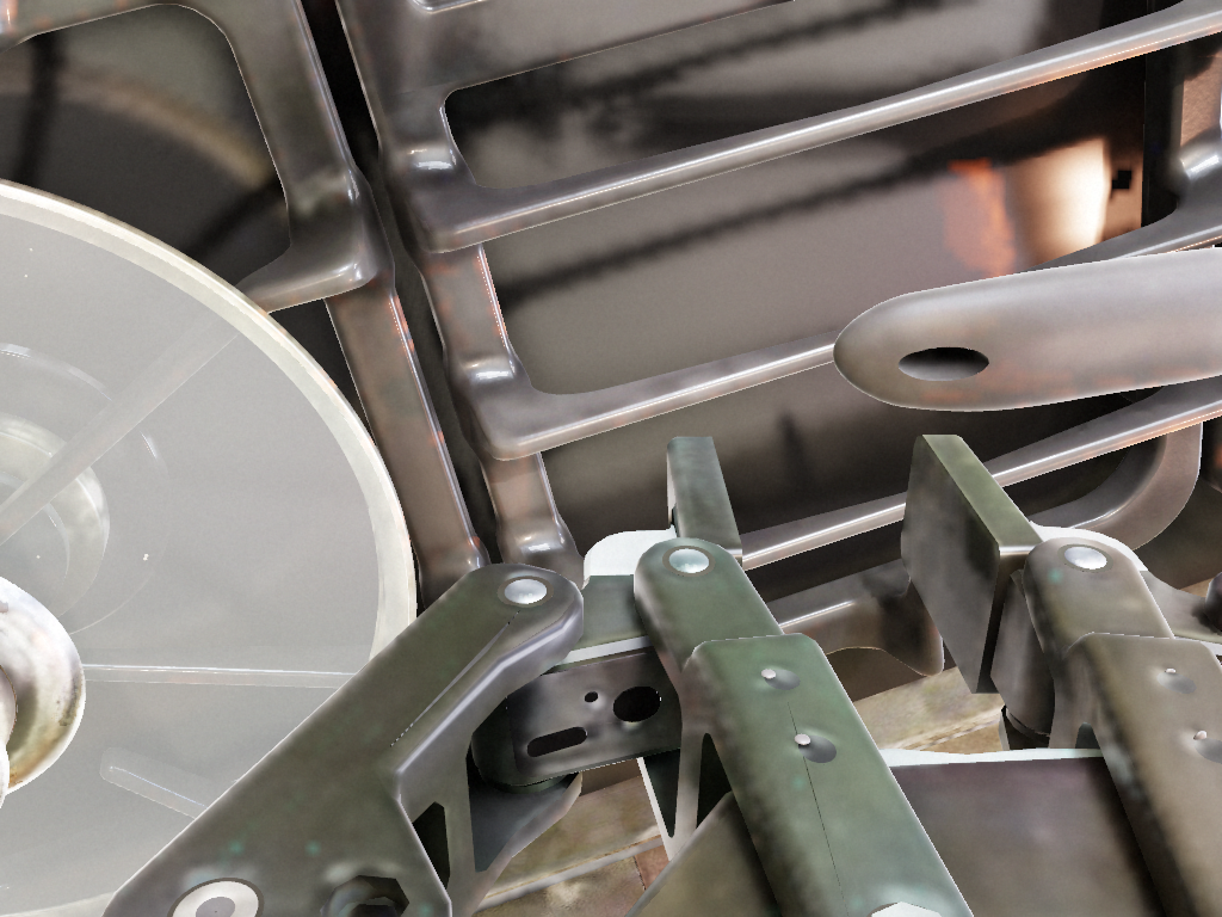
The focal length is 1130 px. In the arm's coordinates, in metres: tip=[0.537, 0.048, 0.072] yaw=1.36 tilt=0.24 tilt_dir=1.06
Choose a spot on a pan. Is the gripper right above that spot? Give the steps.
Pan: at (1005, 368)
Going straight down, the gripper lands at: (597, 233)
Gap right in the picture ≈ 0.047 m
Gap up in the picture ≈ 0.006 m, ignoring height (the point only appears below the landing spot because of the viewpoint)
Picture right, in the arm's axes = (cos(yaw), sin(yaw)) = (cos(1.36), sin(1.36)) = (0.209, 0.978)
Picture up, in the arm's axes = (-sin(yaw), cos(yaw)) = (-0.978, 0.209)
Move = gap right * picture right + gap up * picture up = 0.047 * (0.209, 0.978) + 0.006 * (-0.978, 0.209) = (0.004, 0.047) m
New position = tip + move = (0.537, 0.048) + (0.004, 0.047) = (0.541, 0.095) m
Distance to move = sqrt(0.004^2 + 0.047^2) = 0.047 m
Lined up (within 0.02 m)? 0.047 >= 0.02, so no
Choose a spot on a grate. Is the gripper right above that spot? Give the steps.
Grate: at (1180, 112)
Going straight down, the gripper lands at: (597, 233)
Gap right in the picture ≈ 0.146 m
Gap up in the picture ≈ 0.029 m
Picture right, in the arm's axes = (cos(yaw), sin(yaw)) = (cos(1.36), sin(1.36)) = (0.209, 0.978)
Picture up, in the arm's axes = (-sin(yaw), cos(yaw)) = (-0.978, 0.209)
Move = gap right * picture right + gap up * picture up = 0.146 * (0.209, 0.978) + 0.029 * (-0.978, 0.209) = (0.002, 0.149) m
New position = tip + move = (0.537, 0.048) + (0.002, 0.149) = (0.539, 0.197) m
Distance to move = sqrt(0.002^2 + 0.149^2) = 0.149 m
Lined up (within 0.02 m)? 0.149 >= 0.02, so no
